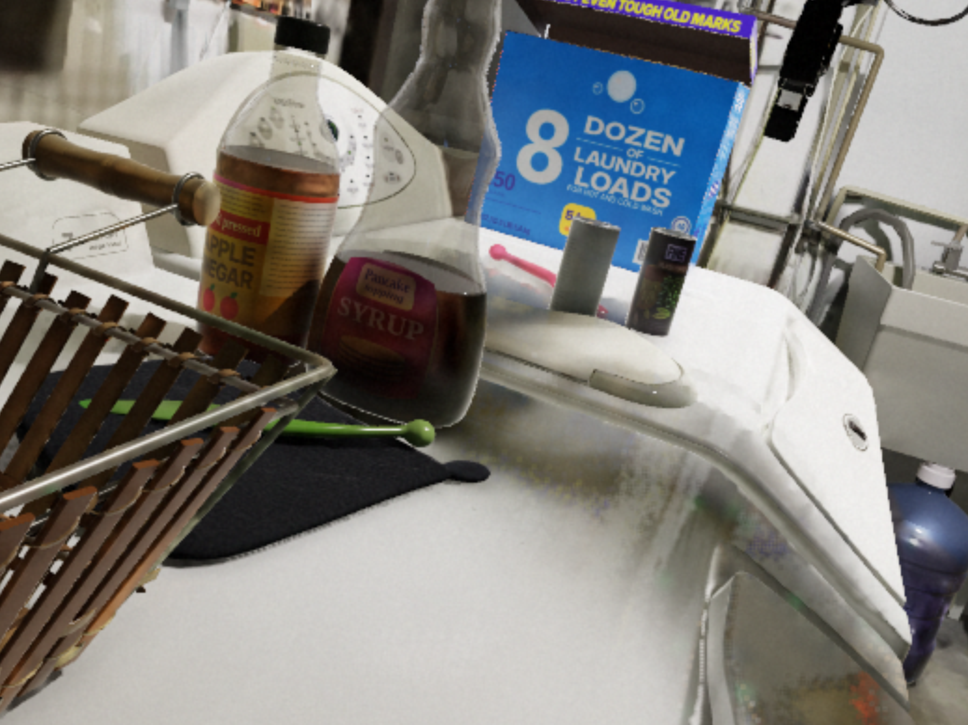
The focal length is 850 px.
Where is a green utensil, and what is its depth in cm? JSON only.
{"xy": [413, 431], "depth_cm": 41.4}
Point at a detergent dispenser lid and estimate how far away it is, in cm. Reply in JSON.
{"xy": [584, 340], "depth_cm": 63.7}
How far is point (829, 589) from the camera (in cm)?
49.6
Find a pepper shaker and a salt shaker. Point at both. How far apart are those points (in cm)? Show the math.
Pepper shaker: pixel (642, 312), depth ≈ 75.1 cm
Salt shaker: pixel (586, 241), depth ≈ 68.9 cm
Difference in the image plane ≈ 8.0 cm
Depth difference = 75.1 − 68.9 = 6.2 cm
Total distance = √(difference in the image plane² + depth difference²) = √(8.0² + 6.2²) = 10.1 cm
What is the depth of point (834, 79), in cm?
216.0
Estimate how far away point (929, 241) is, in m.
2.191
